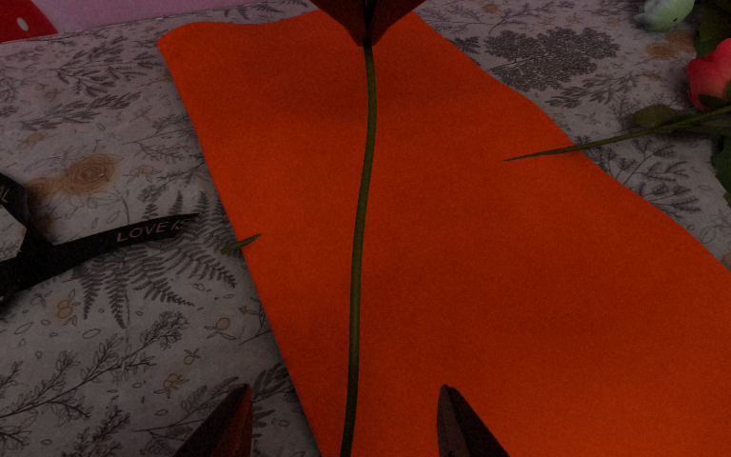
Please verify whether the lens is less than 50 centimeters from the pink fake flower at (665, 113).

Yep.

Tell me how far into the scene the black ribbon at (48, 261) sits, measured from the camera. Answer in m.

0.27 meters.

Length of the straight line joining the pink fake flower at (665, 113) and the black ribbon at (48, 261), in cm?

49 centimeters.

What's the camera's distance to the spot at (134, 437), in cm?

21 centimeters.

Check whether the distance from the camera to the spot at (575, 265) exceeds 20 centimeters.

Yep.

